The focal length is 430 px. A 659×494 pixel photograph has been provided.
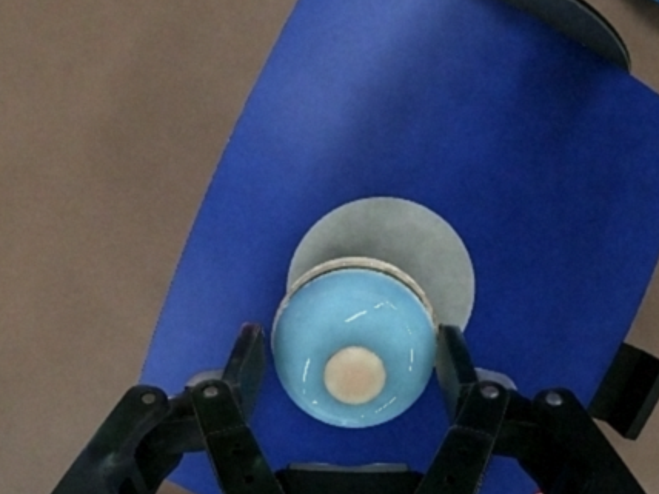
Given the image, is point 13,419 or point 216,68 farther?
point 13,419

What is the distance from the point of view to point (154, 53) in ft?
1.012

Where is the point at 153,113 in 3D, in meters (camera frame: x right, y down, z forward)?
(-0.141, -0.103, 0.314)

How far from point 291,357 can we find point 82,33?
0.349 meters

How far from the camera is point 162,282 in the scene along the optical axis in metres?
0.328

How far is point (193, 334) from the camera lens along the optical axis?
19.8 centimetres

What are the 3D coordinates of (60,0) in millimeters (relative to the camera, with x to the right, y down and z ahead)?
(-259, -222, 308)

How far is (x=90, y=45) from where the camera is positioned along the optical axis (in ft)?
1.020

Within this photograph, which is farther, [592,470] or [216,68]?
[216,68]

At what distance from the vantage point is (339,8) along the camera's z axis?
17.7 centimetres

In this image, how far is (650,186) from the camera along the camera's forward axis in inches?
6.92

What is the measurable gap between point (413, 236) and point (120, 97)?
27.1cm

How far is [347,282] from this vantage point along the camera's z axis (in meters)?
0.146

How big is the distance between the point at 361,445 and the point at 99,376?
0.264 metres

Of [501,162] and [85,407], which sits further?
[85,407]

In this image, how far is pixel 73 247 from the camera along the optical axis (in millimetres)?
331

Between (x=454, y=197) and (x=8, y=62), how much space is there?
425mm
